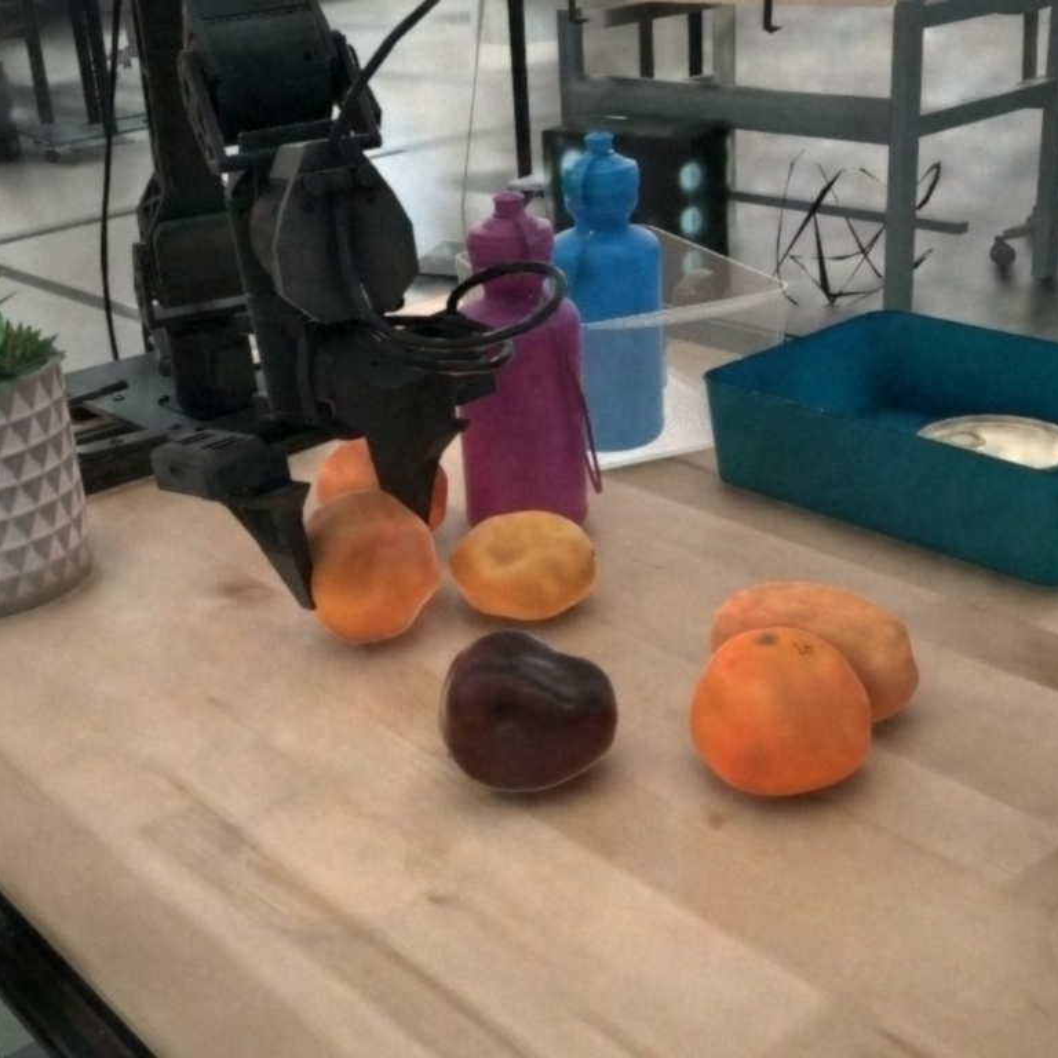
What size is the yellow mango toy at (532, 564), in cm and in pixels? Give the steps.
True size ≈ 7.6 cm
Endpoints: (451, 578), (596, 554)
Apparent size = √((596 − 451)² + (578 − 554)²) = 147 px
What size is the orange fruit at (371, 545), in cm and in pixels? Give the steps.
True size ≈ 7.6 cm
Endpoints: (368, 489), (378, 640)
Apparent size = √((378 − 368)² + (640 − 489)²) = 151 px
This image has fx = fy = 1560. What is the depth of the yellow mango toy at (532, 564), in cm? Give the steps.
Distance from the camera = focal length × true size / apparent size = 1560 × 7.6 / 147 = 80.7 cm
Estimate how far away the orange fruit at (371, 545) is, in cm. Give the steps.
Distance from the camera = focal length × true size / apparent size = 1560 × 7.6 / 151 = 78.5 cm
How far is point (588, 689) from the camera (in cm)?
65.4
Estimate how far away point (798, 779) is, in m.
0.628
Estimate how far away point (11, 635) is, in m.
0.847
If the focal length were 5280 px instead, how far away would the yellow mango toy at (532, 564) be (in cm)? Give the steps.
Distance from the camera = focal length × true size / apparent size = 5280 × 7.6 / 147 = 273.0 cm
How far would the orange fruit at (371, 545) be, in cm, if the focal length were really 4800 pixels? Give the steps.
Distance from the camera = focal length × true size / apparent size = 4800 × 7.6 / 151 = 241.6 cm
